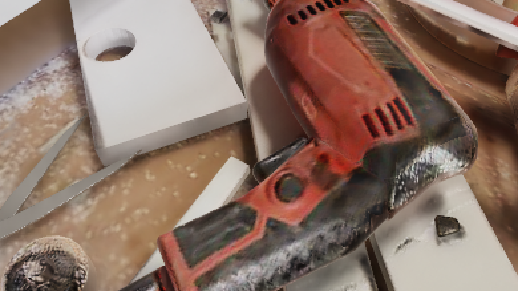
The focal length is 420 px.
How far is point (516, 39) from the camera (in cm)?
21.3
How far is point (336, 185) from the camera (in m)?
0.19
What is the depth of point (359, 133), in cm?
19.8
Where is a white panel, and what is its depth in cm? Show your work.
Pixel: (187, 71)
Edges: (85, 87), (201, 22)
Size in the image = √((201 − 85)² + (87 − 22)²) = 133 px
Actual size ≈ 9.5 cm
Depth = focal length × actual size ÷ size in the image = 420 × 9.5 ÷ 133 = 30.0 cm
